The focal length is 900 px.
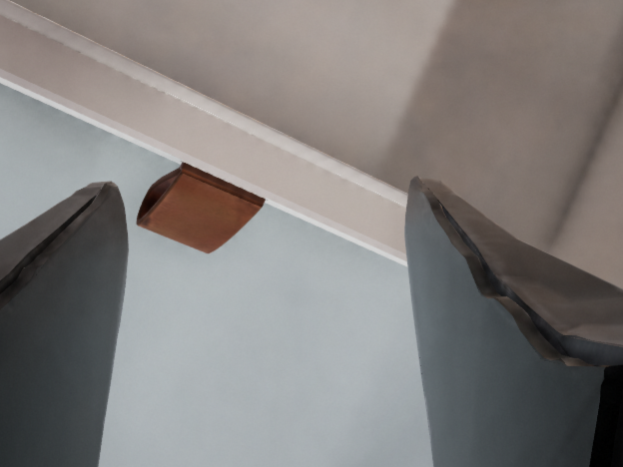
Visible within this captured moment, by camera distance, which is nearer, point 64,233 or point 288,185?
point 64,233

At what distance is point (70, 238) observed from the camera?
0.374ft

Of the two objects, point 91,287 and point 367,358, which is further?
point 367,358

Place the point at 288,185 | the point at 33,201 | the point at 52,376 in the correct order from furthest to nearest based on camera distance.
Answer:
the point at 33,201 → the point at 288,185 → the point at 52,376

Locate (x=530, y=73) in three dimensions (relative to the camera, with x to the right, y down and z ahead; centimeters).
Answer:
(6.7, -4.9, 27.2)

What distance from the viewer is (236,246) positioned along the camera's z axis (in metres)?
0.264

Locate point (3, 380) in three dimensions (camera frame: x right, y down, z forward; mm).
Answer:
(-31, 15, 90)

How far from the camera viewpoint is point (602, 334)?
6.9cm

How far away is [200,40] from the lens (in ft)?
0.792

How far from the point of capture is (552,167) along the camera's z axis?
0.279 metres

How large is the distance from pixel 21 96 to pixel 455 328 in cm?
16.9

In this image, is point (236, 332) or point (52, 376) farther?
point (236, 332)

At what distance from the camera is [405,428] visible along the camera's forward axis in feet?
0.946

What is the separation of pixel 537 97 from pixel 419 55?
0.041 meters

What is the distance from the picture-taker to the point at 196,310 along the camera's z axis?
0.263 m

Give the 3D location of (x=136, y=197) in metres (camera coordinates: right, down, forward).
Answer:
(-0.049, -0.010, 0.253)

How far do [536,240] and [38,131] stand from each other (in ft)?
0.499

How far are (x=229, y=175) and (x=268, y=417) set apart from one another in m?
0.115

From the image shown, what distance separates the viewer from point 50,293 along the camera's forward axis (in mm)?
106

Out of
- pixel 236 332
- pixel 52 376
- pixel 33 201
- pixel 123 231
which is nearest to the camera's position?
pixel 52 376

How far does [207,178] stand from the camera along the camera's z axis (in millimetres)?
194

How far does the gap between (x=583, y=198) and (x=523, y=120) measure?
1.22 inches
